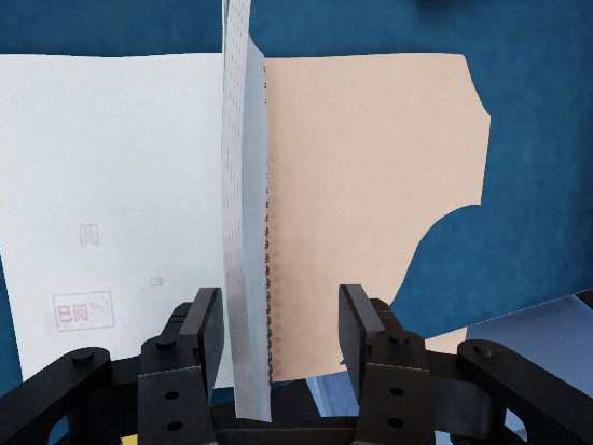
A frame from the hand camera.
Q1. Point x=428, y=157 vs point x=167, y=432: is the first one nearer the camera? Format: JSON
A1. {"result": false}

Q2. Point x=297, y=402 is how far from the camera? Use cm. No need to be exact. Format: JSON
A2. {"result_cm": 53}

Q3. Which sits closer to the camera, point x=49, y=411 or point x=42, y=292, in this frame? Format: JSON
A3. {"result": "point x=49, y=411"}

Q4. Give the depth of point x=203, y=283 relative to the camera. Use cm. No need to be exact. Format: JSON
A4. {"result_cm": 29}

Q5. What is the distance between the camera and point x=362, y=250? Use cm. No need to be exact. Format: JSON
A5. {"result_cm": 31}

